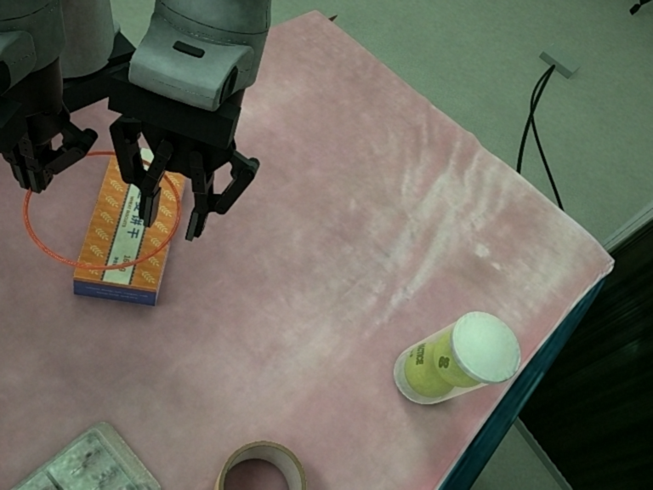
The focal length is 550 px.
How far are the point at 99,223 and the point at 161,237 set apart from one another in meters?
0.072

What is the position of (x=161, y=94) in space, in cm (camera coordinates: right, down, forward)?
(-11.5, -10.5, 38.4)

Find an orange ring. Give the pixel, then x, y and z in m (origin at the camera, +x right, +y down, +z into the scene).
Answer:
(51, 254), at (-0.250, 0.009, 0.503)

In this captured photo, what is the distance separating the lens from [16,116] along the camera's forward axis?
0.373 m

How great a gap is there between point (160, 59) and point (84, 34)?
0.469 m

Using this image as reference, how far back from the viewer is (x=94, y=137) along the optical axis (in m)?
0.478

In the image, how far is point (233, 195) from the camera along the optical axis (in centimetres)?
51.2

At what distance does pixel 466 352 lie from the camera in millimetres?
573

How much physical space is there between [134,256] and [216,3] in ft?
1.092

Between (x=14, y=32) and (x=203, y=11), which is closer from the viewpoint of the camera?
(x=14, y=32)

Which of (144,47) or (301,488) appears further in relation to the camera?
(301,488)

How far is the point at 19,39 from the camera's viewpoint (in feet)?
1.177

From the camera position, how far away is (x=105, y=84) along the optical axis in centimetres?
84.0

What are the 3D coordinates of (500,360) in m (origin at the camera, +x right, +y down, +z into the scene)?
(0.182, 0.121, 0.579)

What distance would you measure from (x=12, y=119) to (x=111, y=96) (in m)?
0.066

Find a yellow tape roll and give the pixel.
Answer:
[249, 451]

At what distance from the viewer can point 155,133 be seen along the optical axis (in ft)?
1.590

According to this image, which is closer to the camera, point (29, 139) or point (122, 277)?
point (29, 139)

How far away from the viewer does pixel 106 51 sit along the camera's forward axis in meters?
0.815

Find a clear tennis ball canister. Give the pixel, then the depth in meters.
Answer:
[434,375], 0.610 meters
